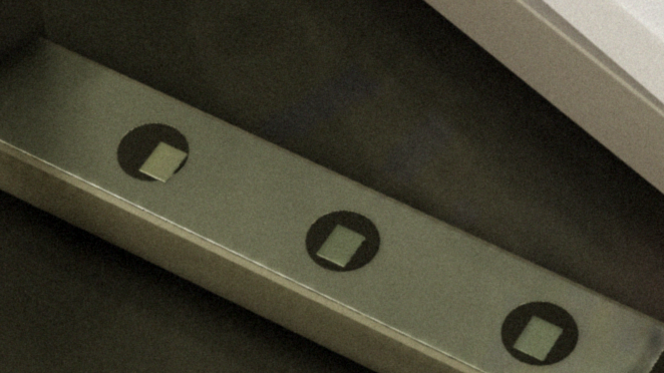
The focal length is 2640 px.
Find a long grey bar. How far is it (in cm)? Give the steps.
Location: (411, 297)
Opposite edges: (323, 346), (395, 199)
Apparent size = sqrt((395 - 323)**2 + (346 - 199)**2) = 164 px
True size ~ 3.5 cm
Distance = focal length * true size / apparent size = 2640 * 3.5 / 164 = 56.3 cm
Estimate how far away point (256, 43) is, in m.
0.613
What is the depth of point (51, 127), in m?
0.580
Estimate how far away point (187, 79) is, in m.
0.608
